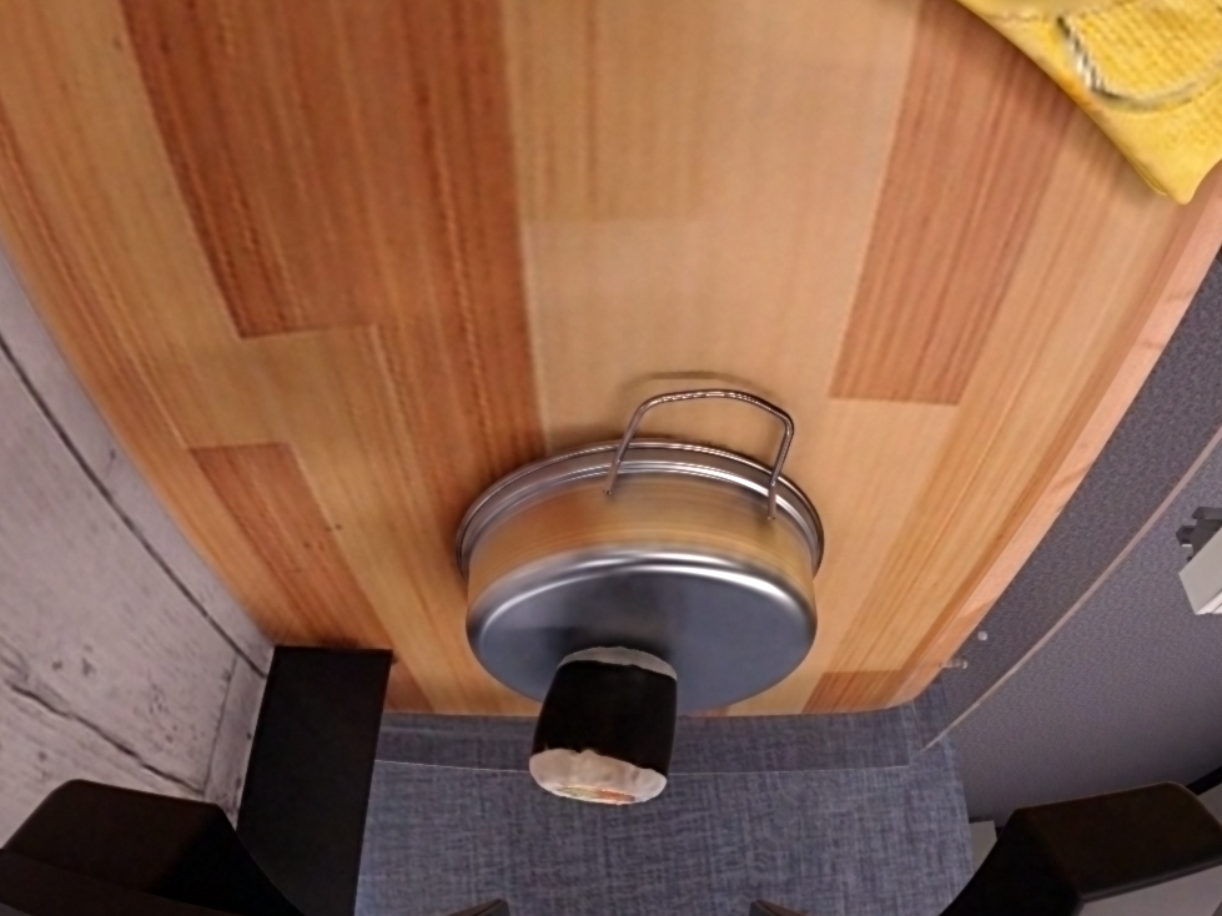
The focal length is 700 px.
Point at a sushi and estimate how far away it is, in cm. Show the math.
Pixel: (587, 739)
Edges: (540, 711), (675, 738)
Size in the image = √((675 - 540)² + (738 - 711)²) = 138 px
Actual size ≈ 3.2 cm
Depth = focal length · actual size / size in the image = 700 · 3.2 / 138 = 16.2 cm
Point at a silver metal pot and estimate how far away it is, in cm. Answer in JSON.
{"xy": [606, 547], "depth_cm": 13.9}
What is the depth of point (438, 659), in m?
0.239
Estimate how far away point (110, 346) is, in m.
0.119
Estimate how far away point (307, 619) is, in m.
0.216
